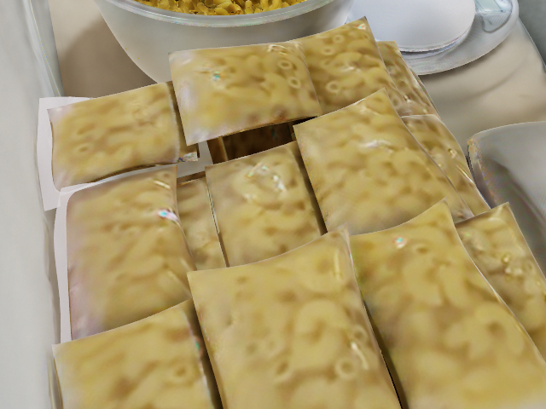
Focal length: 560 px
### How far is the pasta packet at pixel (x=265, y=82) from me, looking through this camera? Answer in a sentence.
The pasta packet at pixel (x=265, y=82) sits about 24.9 cm away.

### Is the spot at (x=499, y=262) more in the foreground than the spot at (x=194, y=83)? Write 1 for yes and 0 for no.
1

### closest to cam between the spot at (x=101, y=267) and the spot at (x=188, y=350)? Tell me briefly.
The spot at (x=188, y=350), I think.

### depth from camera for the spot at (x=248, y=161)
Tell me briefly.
Estimated at 24.1 cm.

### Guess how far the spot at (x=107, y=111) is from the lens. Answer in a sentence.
I'd say 25.2 cm.

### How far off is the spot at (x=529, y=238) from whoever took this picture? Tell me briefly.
Looks like 32.7 cm.

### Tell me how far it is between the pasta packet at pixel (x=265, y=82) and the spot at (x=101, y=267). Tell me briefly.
Estimated: 10.6 cm.

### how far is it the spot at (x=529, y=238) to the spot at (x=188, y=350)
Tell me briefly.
Roughly 23.4 cm.

